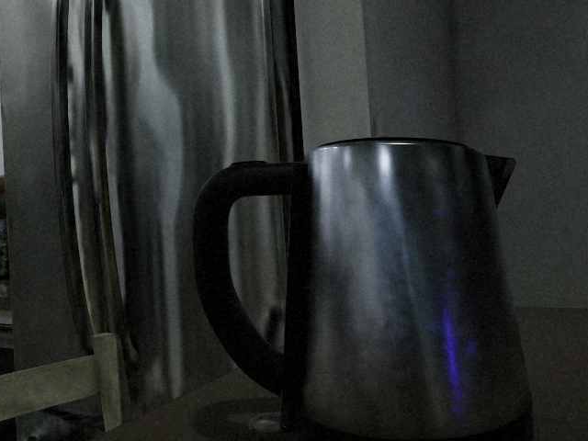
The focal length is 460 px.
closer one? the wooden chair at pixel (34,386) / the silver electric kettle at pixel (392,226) The silver electric kettle
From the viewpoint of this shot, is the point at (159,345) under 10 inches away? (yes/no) No
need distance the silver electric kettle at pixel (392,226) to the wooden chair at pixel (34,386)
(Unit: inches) Around 18.0 inches
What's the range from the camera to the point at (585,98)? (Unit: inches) Around 45.6 inches
